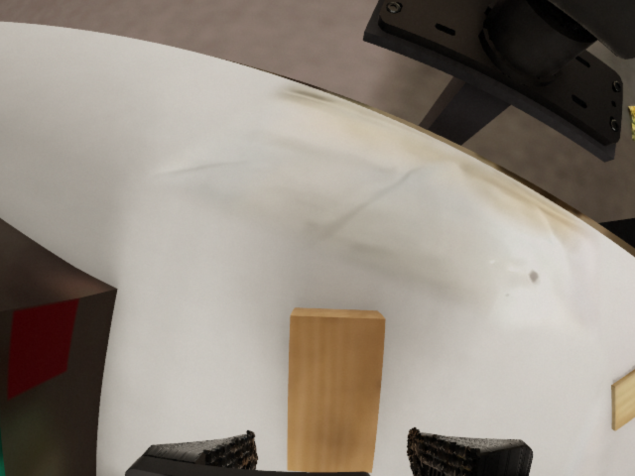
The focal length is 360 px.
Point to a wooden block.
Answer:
(332, 390)

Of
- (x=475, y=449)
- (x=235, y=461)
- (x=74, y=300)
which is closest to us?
(x=475, y=449)

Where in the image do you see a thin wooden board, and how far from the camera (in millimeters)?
[633,394], 203 millimeters

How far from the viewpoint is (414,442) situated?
5.83 inches

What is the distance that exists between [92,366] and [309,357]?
0.151 m

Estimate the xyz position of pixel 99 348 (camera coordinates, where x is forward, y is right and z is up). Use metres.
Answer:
(0.208, -0.149, -0.074)

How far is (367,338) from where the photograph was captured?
0.186 meters

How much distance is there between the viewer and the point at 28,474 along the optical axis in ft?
0.425

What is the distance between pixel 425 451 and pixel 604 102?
10.58 inches

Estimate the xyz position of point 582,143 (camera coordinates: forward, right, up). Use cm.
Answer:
(21.5, 19.9, 7.4)

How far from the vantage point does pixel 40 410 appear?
0.146 meters

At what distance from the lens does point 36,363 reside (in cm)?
14.1

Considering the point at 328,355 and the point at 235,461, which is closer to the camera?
the point at 235,461

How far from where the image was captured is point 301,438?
184 millimetres

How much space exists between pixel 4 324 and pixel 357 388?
0.181 metres

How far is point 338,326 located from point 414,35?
0.618ft

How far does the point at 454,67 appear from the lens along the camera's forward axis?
21.4 centimetres

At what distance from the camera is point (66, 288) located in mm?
179

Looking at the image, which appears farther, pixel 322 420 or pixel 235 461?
pixel 322 420
